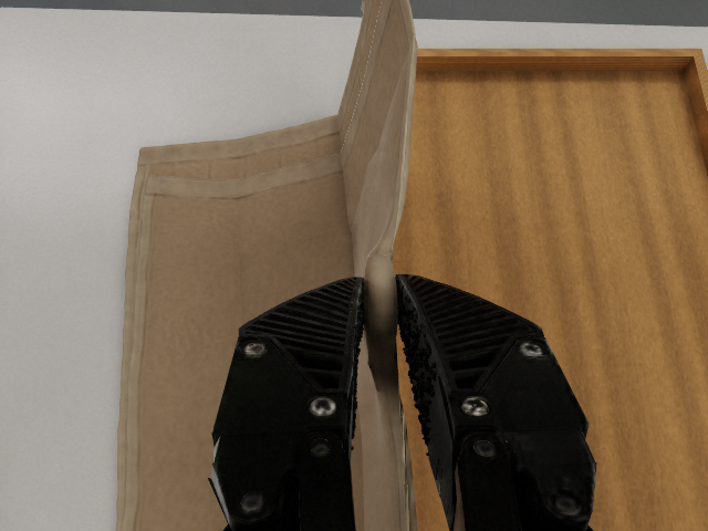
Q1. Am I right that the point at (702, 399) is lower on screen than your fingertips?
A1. yes

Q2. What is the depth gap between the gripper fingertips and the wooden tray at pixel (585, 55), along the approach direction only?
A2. 12.5 in

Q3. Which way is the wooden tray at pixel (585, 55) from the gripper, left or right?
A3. right

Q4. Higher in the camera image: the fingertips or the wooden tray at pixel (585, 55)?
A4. the wooden tray at pixel (585, 55)

